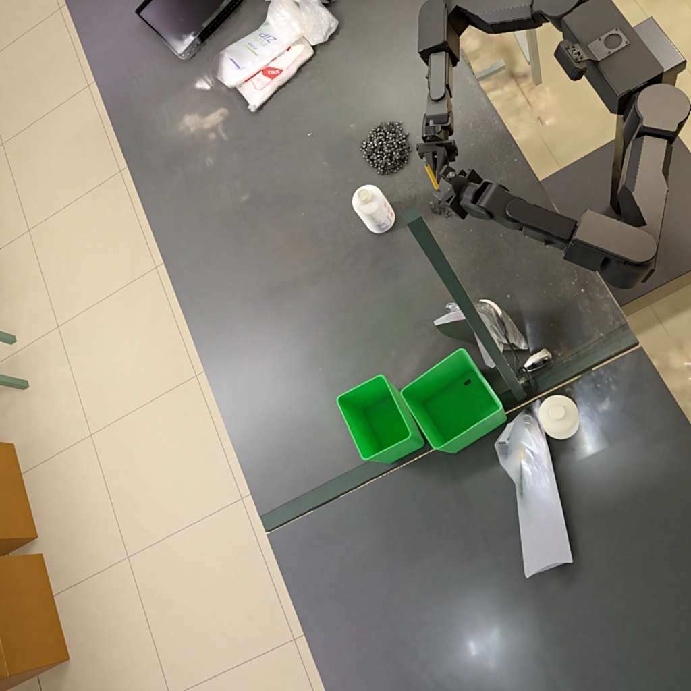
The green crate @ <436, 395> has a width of 0.22 m.
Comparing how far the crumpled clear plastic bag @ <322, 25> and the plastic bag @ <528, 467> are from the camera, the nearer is the plastic bag.
